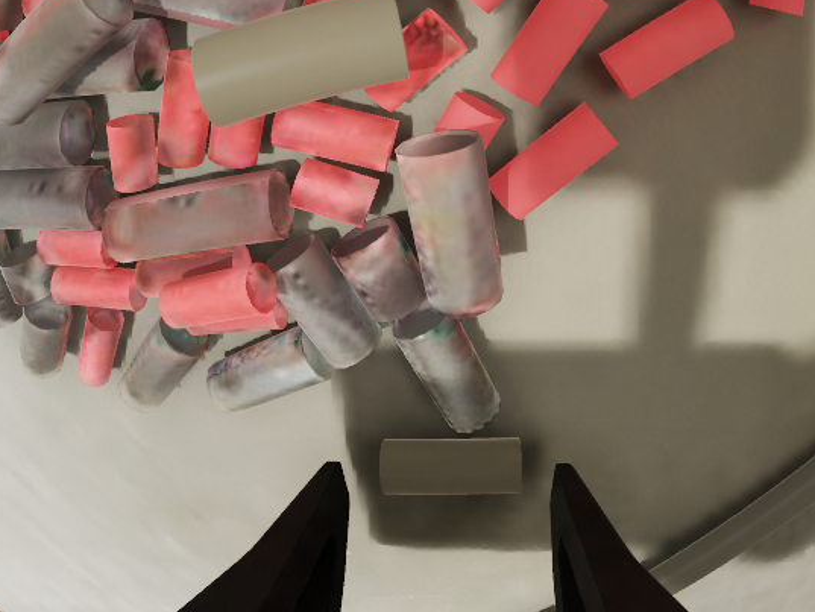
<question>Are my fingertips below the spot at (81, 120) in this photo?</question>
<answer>yes</answer>
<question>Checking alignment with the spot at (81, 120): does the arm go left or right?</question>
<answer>left</answer>
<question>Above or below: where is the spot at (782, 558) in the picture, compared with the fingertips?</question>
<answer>below</answer>
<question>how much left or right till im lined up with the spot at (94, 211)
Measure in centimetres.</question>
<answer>left by 6.3</answer>
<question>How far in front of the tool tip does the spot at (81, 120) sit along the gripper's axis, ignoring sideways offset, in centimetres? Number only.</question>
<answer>0.8</answer>
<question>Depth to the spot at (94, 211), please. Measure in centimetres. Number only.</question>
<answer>8.4</answer>
